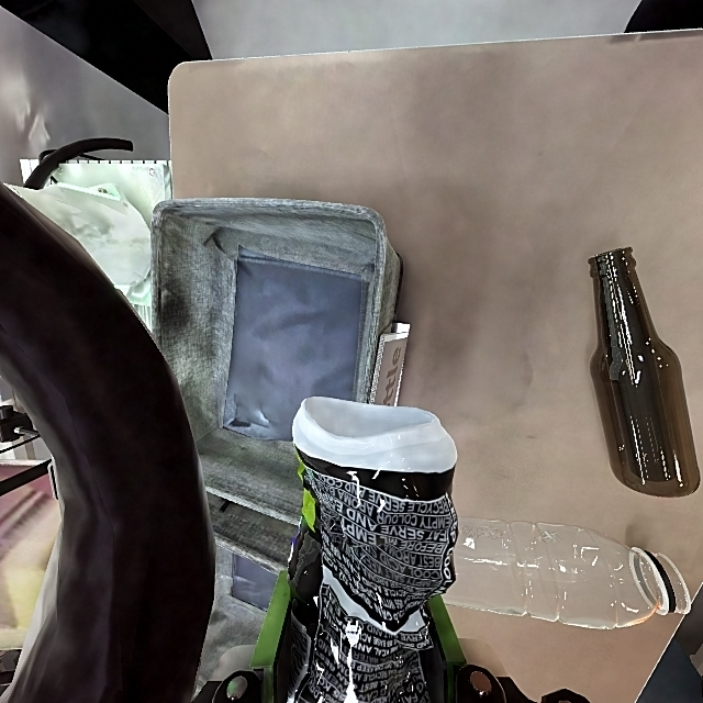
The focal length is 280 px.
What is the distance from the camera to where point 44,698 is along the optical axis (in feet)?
0.074

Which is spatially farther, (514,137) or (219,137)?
(219,137)

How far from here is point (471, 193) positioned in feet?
0.831

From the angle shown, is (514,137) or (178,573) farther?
(514,137)

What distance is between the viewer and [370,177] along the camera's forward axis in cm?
27.2

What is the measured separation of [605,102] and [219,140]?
0.348 meters

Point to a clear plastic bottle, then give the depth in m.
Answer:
[591,571], 0.237 m

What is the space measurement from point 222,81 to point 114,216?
28.4 cm

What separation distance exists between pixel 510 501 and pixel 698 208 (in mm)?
300

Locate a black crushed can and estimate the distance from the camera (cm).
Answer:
[372,549], 8.0 cm

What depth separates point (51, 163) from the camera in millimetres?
509

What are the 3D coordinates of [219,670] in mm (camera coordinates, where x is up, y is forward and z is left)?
(-93, 83, 39)

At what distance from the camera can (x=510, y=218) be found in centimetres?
25.0

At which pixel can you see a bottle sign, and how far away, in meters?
(389,395), 0.276 meters

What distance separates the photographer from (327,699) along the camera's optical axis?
8.6 cm

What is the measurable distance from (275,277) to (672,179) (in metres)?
0.349

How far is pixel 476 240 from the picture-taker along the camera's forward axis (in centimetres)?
26.0

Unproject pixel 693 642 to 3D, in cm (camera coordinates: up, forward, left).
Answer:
(-115.1, 112.6, -135.6)

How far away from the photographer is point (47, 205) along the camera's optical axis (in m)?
0.365
